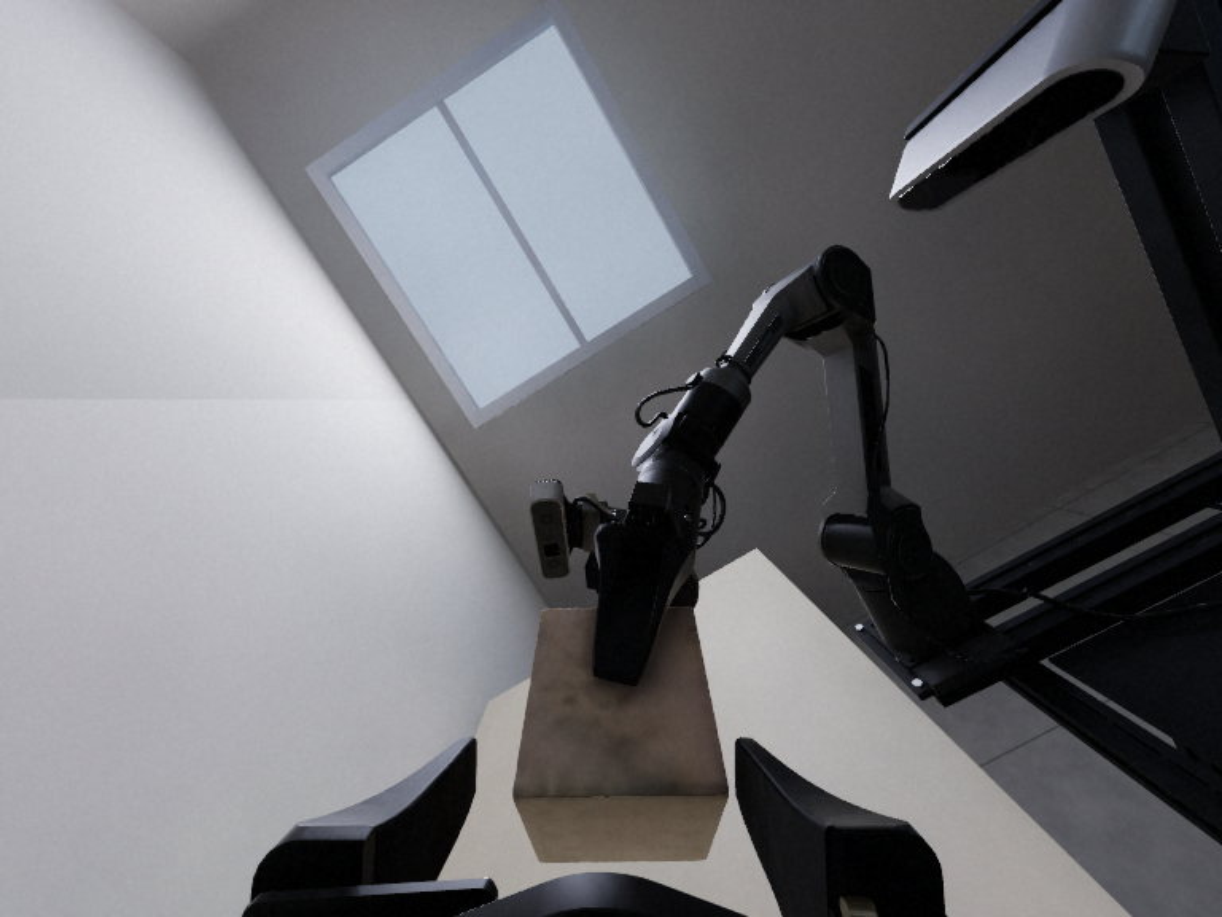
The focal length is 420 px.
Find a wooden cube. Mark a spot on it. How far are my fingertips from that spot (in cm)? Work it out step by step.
Where the fingertips would meet: pixel (605, 769), depth ≈ 15.8 cm
Wooden cube: pixel (594, 780), depth ≈ 15.2 cm
Ahead = object depth − fingertip depth = 15.2 − 15.8 = -0.6 cm
Right of the fingertips ≈ -0.4 cm
Down from the fingertips ≈ -0.1 cm
Straight-line distance = √(ahead² + right² + down²) = √((-0.6)² + (-0.4)² + (-0.1)²) = 0.7 cm
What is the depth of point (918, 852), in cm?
9.3
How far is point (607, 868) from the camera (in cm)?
46.4
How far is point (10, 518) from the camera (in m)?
0.43
